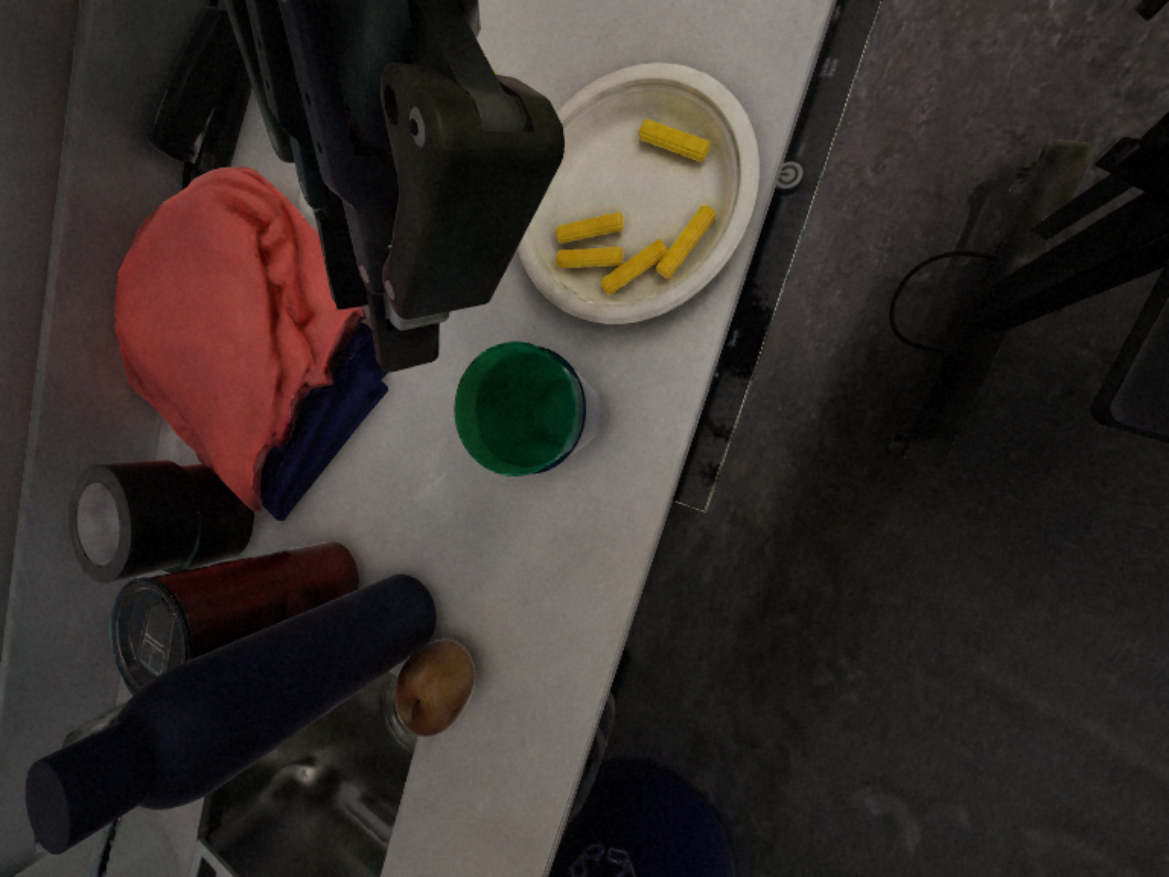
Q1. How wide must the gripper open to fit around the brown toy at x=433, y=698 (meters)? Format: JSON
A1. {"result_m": 0.059}

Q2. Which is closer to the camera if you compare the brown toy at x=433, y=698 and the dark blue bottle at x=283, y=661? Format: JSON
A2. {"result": "dark blue bottle"}

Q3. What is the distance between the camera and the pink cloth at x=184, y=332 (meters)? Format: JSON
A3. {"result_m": 0.406}

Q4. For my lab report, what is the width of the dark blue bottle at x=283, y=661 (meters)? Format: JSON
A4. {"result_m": 0.071}

